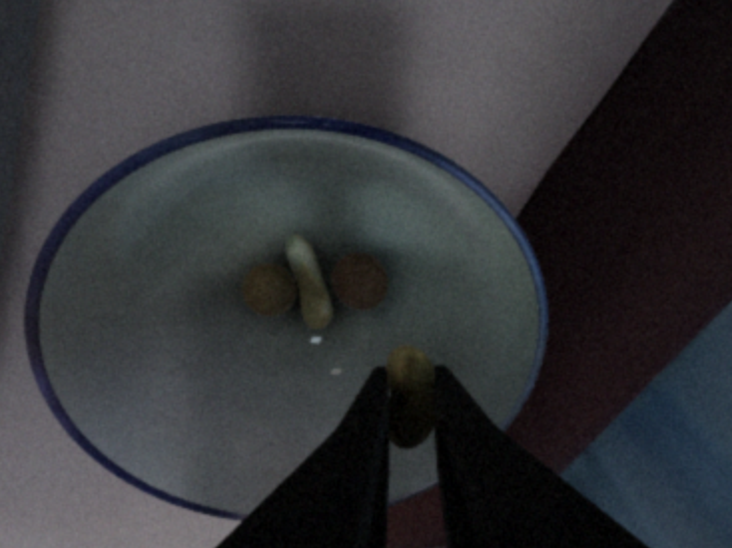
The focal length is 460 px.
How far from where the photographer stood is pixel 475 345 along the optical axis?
163mm

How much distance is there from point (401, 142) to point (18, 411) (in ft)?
0.715

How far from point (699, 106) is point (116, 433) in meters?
0.239

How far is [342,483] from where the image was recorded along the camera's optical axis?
0.064 m

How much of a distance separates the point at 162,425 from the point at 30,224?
87mm

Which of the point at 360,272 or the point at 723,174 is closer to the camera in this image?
the point at 360,272

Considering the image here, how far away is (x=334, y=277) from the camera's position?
0.571 ft

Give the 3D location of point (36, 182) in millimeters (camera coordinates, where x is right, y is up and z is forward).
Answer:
(-110, 31, 169)

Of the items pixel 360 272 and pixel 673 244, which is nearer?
pixel 360 272

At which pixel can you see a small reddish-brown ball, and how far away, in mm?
[358, 272], 169 mm

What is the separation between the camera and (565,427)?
26.5 cm

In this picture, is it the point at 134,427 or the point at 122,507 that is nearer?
the point at 134,427

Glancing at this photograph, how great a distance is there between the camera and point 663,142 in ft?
0.598

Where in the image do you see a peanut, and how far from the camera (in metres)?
(403, 423), 0.111 metres

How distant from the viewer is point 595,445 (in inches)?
11.08

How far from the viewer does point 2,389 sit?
0.210 m

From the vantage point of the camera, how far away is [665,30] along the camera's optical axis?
0.162 metres

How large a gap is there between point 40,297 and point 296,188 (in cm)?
8.0

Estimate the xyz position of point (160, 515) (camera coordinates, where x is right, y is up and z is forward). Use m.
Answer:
(-0.113, -0.135, 0.262)
